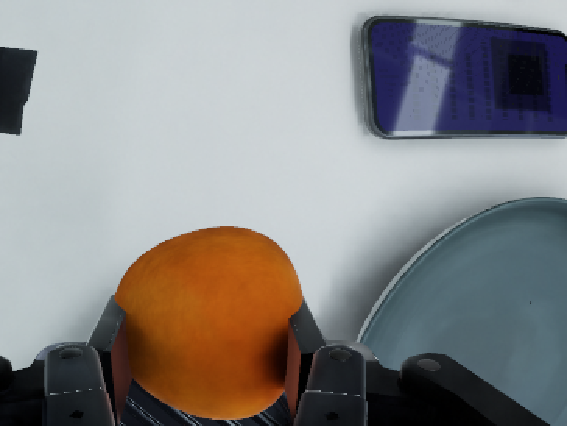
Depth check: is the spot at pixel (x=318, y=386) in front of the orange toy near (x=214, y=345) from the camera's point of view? Yes
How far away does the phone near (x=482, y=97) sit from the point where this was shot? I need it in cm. 29.1 centimeters
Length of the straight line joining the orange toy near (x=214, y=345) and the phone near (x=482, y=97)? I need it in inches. 9.5 inches
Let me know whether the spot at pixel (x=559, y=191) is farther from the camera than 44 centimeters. No
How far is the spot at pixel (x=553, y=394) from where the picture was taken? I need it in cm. 34.5 centimeters
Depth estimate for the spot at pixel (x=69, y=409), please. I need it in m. 0.072 meters
